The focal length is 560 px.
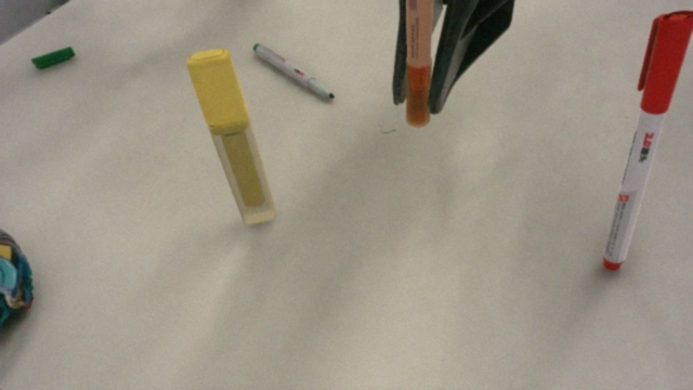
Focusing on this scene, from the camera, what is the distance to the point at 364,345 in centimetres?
28.5

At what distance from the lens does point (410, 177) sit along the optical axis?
0.379 m

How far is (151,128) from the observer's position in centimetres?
47.2

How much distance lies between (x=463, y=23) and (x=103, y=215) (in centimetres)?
27.9

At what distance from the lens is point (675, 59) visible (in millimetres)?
214

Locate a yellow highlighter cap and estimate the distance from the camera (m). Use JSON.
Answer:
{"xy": [213, 65], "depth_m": 0.287}

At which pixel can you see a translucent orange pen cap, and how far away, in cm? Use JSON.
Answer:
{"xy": [419, 98], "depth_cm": 27.5}

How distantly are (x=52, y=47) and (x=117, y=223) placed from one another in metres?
0.361

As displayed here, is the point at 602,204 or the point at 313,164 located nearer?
the point at 602,204

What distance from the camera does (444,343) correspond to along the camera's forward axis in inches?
10.98

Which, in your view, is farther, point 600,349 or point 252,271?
point 252,271

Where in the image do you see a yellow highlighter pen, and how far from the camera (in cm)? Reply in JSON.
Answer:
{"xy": [246, 155], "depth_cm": 32.6}

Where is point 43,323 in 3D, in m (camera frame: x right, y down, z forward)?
(-0.177, 0.075, 0.325)

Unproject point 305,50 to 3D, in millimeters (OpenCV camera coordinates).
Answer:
(-40, -141, 543)

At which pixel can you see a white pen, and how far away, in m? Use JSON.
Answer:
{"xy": [625, 219], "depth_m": 0.272}

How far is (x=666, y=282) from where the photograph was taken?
0.289 m

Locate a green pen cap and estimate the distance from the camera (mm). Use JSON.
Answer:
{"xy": [66, 52], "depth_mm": 596}

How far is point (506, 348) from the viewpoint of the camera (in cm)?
27.2

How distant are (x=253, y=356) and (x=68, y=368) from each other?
10.2cm

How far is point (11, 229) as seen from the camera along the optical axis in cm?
39.5

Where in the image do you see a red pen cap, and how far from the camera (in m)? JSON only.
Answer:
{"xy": [666, 26], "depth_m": 0.208}

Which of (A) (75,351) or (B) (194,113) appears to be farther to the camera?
(B) (194,113)

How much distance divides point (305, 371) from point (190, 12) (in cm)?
51.4
